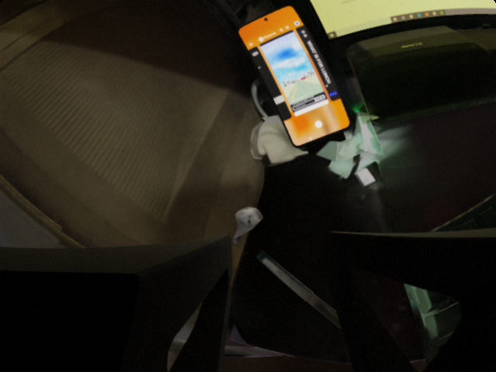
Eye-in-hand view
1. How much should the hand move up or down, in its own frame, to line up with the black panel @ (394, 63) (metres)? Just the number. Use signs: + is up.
0.123
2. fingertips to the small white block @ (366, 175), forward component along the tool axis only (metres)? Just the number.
0.113
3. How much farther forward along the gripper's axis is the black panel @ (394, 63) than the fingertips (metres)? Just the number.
0.091
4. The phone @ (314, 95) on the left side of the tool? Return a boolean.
False
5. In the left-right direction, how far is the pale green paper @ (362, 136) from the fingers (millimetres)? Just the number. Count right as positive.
115
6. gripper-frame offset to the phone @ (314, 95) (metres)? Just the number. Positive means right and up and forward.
[0.065, 0.097, 0.170]
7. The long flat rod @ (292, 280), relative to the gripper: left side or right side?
right
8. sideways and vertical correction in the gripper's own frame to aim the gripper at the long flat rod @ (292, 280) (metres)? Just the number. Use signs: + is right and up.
[0.025, -0.069]
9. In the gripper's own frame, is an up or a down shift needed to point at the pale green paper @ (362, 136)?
up
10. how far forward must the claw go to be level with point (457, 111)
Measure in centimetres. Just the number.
9.5
